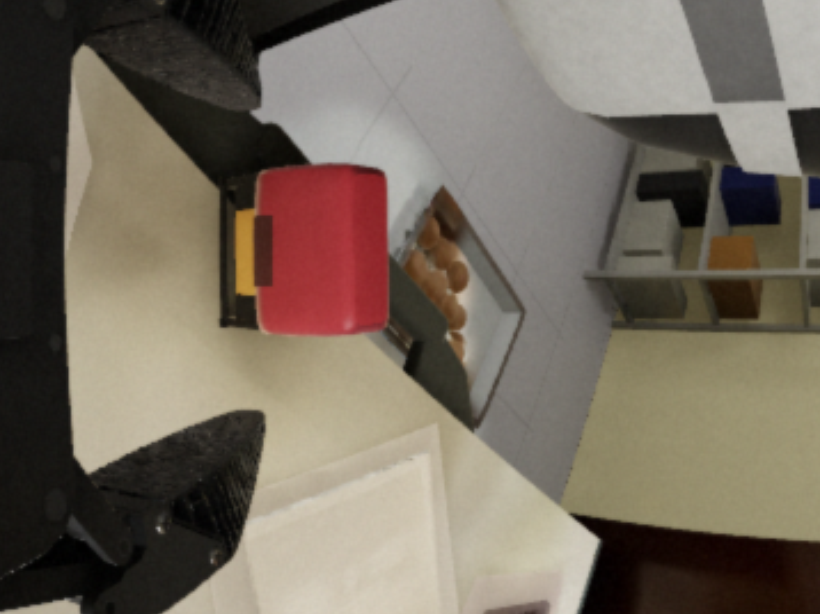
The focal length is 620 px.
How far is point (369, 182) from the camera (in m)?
0.234
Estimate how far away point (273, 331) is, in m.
0.247
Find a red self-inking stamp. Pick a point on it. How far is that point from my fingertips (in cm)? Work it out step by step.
Where the fingertips would meet: at (271, 260), depth: about 19.8 cm
Red self-inking stamp: at (337, 241), depth: about 22.6 cm
Forward = object depth - fingertip depth = 22.6 - 19.8 = 2.8 cm
Right of the fingertips: about 1.7 cm
Down from the fingertips: about -0.6 cm
Straight-line distance = sqrt(forward^2 + right^2 + down^2) = sqrt(2.8^2 + 1.7^2 + (-0.6)^2) = 3.3 cm
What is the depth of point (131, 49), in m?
0.124
